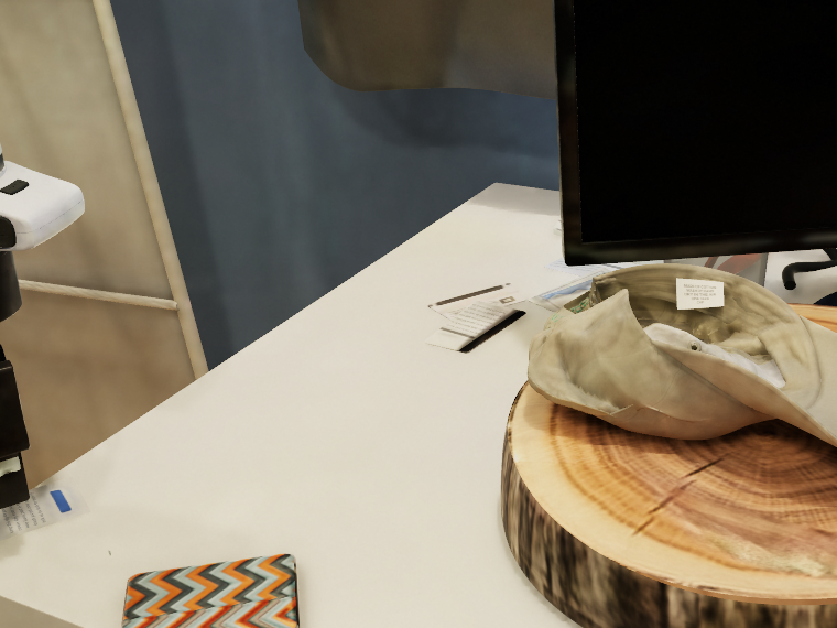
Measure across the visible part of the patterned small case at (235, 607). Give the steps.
Real size ~ 10.3 cm
Endpoints: (121, 624), (299, 599)
Size in pixels = sqrt((299 - 121)**2 + (624 - 599)**2) = 180 px
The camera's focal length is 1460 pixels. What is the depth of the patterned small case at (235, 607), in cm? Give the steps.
Depth = focal length * real size / size in pixels = 1460 * 10.3 / 180 = 83.5 cm
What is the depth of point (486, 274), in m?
1.303
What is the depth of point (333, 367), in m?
1.155
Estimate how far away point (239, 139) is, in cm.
171.8
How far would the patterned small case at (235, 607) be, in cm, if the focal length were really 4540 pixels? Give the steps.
Depth = focal length * real size / size in pixels = 4540 * 10.3 / 180 = 259.8 cm
